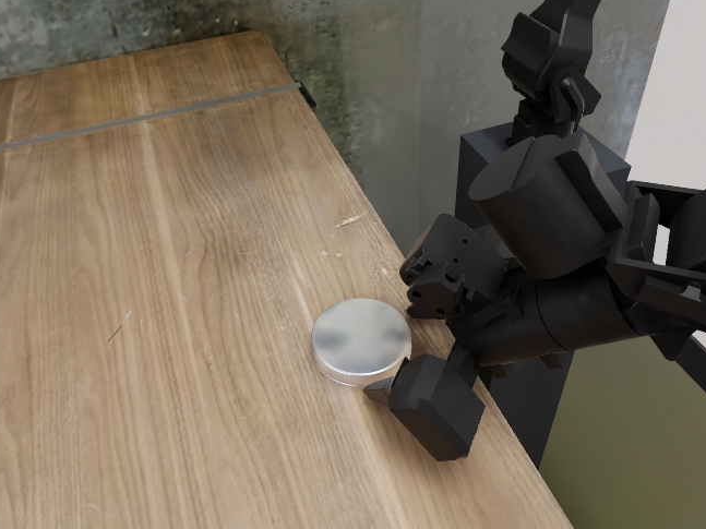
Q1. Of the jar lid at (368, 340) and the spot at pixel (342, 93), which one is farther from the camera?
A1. the spot at pixel (342, 93)

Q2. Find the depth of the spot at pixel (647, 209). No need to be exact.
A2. 33 cm

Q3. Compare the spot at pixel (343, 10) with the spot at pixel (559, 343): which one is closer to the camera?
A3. the spot at pixel (559, 343)

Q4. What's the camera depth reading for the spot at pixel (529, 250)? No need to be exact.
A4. 33 cm

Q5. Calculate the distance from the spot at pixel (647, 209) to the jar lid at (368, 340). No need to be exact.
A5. 24 cm

